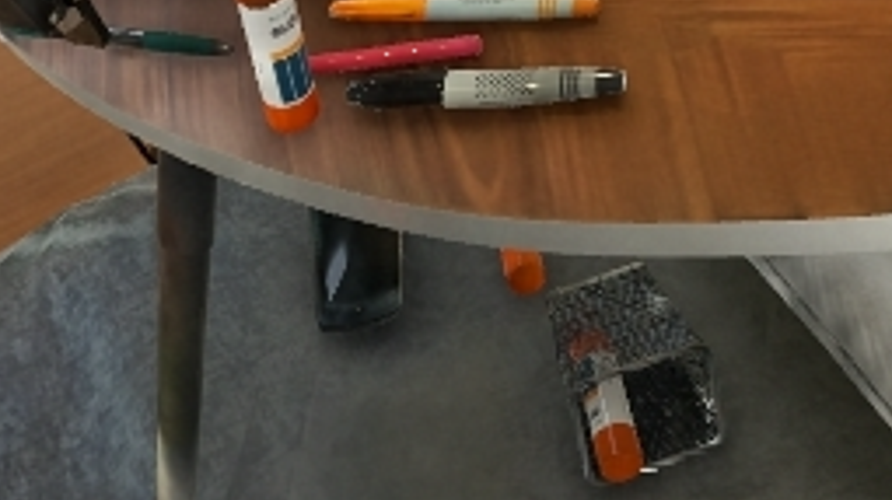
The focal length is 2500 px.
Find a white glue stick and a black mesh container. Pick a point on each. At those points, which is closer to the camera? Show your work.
White glue stick: pixel (274, 47), depth ≈ 118.0 cm
Black mesh container: pixel (610, 302), depth ≈ 161.2 cm
Comparison: 118.0 < 161.2
Answer: white glue stick
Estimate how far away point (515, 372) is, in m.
1.674
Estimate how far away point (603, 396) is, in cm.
161.2
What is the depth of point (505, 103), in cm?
119.6
